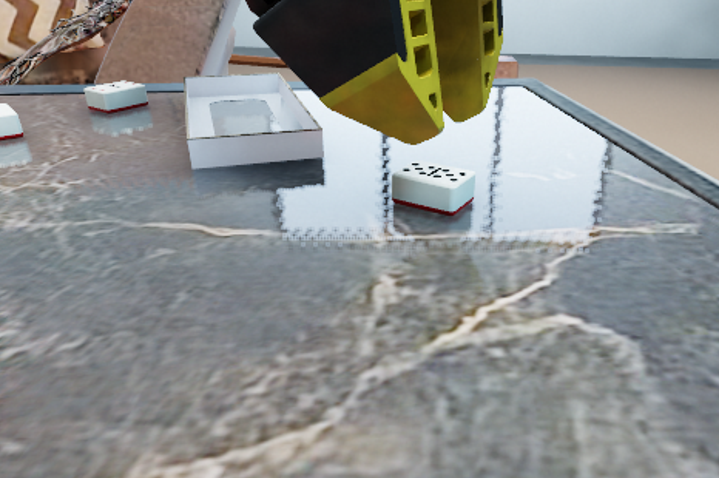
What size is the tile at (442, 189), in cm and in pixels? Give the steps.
Real size ≈ 3.4 cm
Edges: (392, 179), (473, 196)
Apparent size = √((473 − 392)² + (196 − 179)²) = 83 px
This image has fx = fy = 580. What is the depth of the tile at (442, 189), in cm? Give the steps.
Distance from the camera = focal length × real size / apparent size = 580 × 3.4 / 83 = 23.8 cm
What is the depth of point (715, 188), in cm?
26.6
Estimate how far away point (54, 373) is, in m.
0.143
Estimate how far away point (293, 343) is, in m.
0.157
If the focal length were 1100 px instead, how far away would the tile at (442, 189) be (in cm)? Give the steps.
Distance from the camera = focal length × real size / apparent size = 1100 × 3.4 / 83 = 45.1 cm
